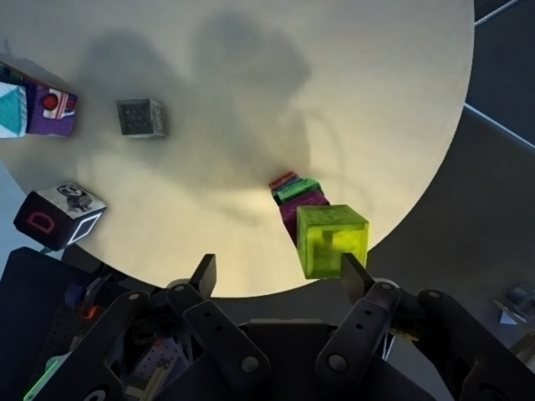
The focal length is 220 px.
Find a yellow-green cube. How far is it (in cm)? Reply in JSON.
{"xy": [313, 244], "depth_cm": 19.6}
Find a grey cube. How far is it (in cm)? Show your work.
Location: (146, 110)
Endpoints: (140, 98), (142, 137)
Span in the image = √((142 - 140)² + (137 - 98)²) = 39 px
Physical span ≈ 6.7 cm
Distance = focal length · physical span / span in the image = 220 · 6.7 / 39 = 37.8 cm
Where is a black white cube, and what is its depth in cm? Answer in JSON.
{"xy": [55, 207], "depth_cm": 36.6}
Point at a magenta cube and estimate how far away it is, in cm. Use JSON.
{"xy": [316, 196], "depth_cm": 27.5}
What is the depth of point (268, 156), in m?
0.443
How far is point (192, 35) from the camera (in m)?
0.394
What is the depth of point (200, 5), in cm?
38.5
